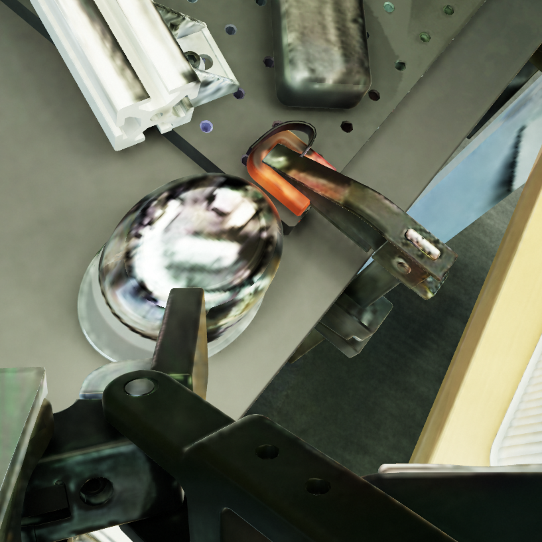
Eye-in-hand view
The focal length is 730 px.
If I'm looking through this camera, how far away is the spot at pixel (x=527, y=211)? 0.526 metres
If I'm looking through this camera, how far away is the spot at pixel (x=137, y=481)? 0.113 metres
If I'm looking through this camera, how far away is the long black box at (x=331, y=34)? 0.349 metres
If I'm looking through this camera, how far away is the spot at pixel (x=18, y=166)? 0.335 metres
If I'm looking through this camera, how far away is the spot at pixel (x=471, y=364)? 0.469 metres
If I'm looking through this camera, how far away is the spot at pixel (x=357, y=104)? 0.364 metres
In this picture, how far from the camera is the spot at pixel (x=364, y=80)? 0.347 metres
